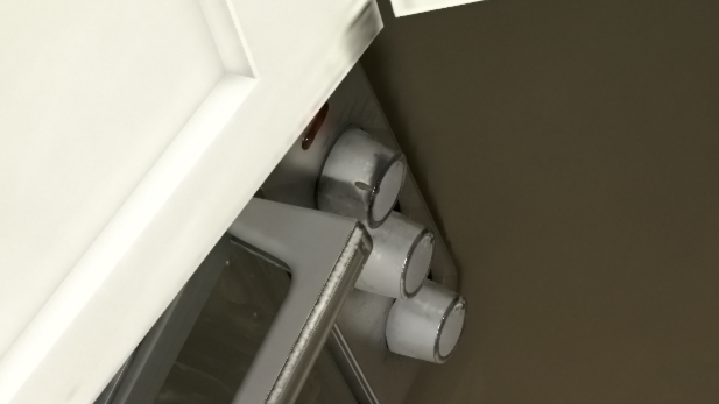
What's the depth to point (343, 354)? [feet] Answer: 5.3
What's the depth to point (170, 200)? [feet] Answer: 4.0
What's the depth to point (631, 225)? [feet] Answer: 5.7
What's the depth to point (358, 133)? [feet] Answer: 5.0
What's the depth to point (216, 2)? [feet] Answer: 3.9
